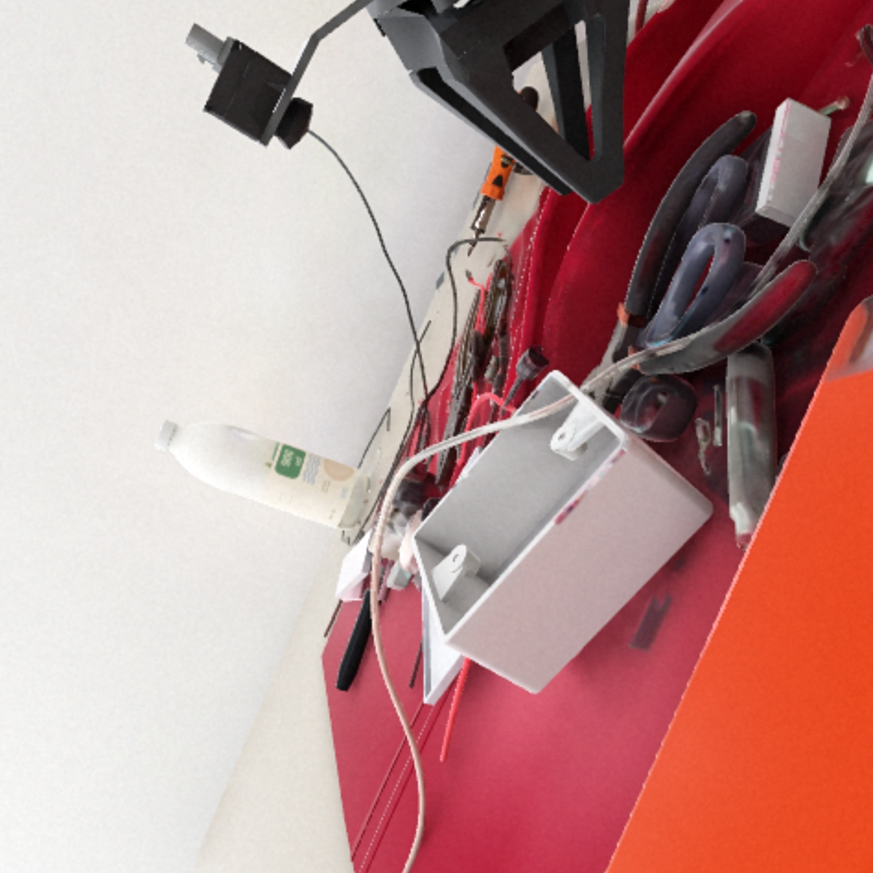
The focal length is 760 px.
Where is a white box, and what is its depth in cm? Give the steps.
Pixel: (584, 549)
Opposite edges: (452, 647), (637, 436)
Size in the image = sqrt((637 - 452)**2 + (647 - 436)**2) = 281 px
Physical size ~ 9.6 cm
Distance from the camera = focal length * physical size / size in the image = 760 * 9.6 / 281 = 26.0 cm
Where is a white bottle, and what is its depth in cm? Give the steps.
Pixel: (326, 490)
Opposite edges: (171, 437), (364, 504)
Size in the image = sqrt((364 - 171)**2 + (504 - 437)**2) = 204 px
Physical size ~ 26.5 cm
Distance from the camera = focal length * physical size / size in the image = 760 * 26.5 / 204 = 98.7 cm
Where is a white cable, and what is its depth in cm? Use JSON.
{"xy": [400, 711], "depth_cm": 38.0}
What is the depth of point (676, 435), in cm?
29.7
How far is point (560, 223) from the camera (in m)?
0.399
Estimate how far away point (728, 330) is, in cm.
24.6
